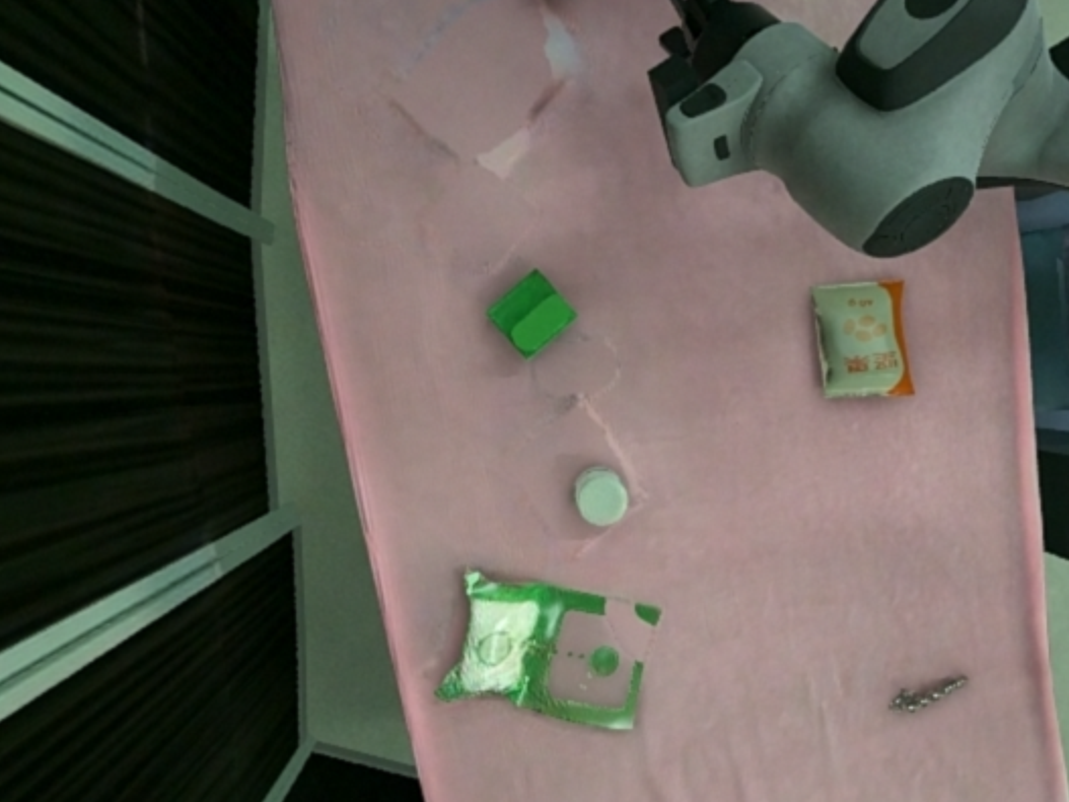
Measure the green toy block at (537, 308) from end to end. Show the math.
Real size ≈ 6.7 cm
Endpoints: (506, 336), (557, 291)
Apparent size = sqrt((557 - 506)^2 + (336 - 291)^2) = 68 px
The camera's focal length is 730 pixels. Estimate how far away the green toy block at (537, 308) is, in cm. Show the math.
Distance = focal length * real size / apparent size = 730 * 6.7 / 68 = 71.9 cm
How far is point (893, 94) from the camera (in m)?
0.43
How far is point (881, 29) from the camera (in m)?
0.43
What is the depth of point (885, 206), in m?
0.44
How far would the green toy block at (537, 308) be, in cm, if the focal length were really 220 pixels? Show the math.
Distance = focal length * real size / apparent size = 220 * 6.7 / 68 = 21.7 cm
